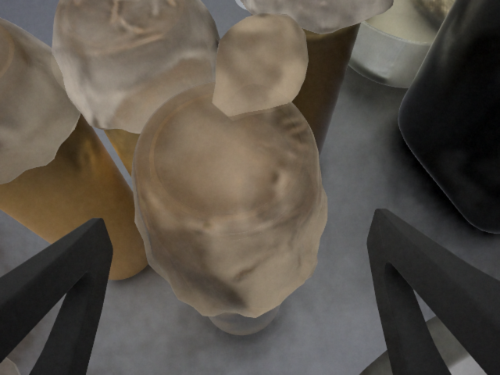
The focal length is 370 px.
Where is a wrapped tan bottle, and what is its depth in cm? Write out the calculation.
Location: (221, 165)
Edges: (132, 189), (319, 164)
Size in pixels = √((319 - 132)² + (189 - 164)²) = 189 px
Actual size ≈ 4.9 cm
Distance from the camera = focal length × actual size / size in pixels = 370 × 4.9 / 189 = 9.6 cm
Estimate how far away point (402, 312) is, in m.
0.091
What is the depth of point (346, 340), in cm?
24.9
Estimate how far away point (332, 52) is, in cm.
18.2
